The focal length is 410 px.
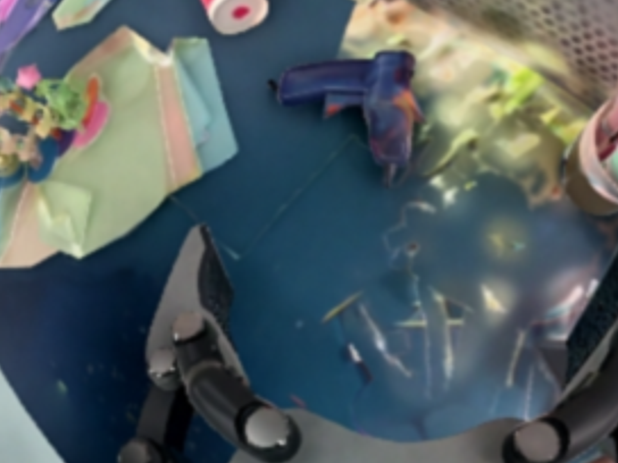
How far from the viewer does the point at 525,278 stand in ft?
0.878

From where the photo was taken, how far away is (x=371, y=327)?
29.0 centimetres

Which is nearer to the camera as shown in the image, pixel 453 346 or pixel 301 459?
pixel 301 459

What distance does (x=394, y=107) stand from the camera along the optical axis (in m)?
0.287

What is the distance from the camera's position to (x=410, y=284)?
0.945 ft

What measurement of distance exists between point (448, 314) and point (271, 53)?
26.8 cm

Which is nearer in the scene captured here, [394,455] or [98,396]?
[394,455]

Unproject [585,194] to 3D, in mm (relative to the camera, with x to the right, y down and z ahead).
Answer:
(192, -28, 244)

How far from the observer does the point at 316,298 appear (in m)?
0.303

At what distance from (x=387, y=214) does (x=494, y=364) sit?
13.6 centimetres

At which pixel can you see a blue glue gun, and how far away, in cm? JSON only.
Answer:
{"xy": [389, 123], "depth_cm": 28.5}

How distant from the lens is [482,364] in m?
0.266

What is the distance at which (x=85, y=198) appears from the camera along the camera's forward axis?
0.367m

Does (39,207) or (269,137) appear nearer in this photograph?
(269,137)

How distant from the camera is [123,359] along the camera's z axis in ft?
1.109

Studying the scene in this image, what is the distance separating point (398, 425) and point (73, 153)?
39.8 centimetres

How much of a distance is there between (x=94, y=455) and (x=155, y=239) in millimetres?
225

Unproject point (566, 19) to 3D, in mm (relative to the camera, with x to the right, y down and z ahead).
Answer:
(164, -147, 212)
